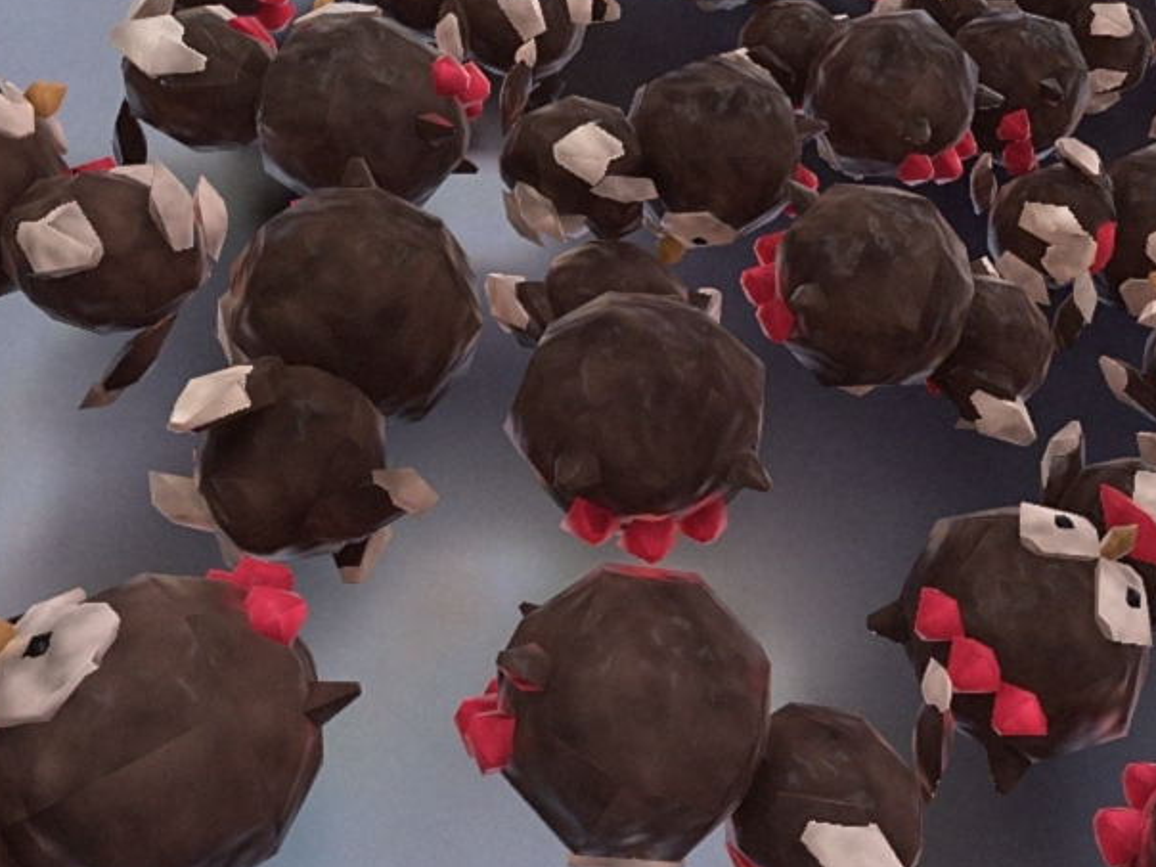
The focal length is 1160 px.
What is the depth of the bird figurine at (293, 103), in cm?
12.1
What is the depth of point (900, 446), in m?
0.132
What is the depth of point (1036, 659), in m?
0.097
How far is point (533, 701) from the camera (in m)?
0.082
